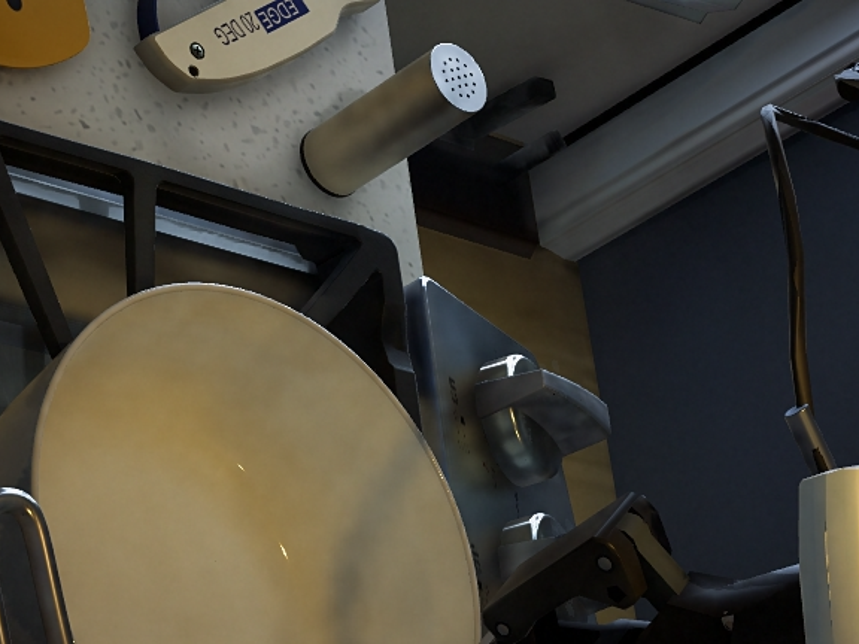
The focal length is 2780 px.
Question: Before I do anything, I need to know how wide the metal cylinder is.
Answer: 30 millimeters.

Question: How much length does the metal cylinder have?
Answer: 84 millimeters.

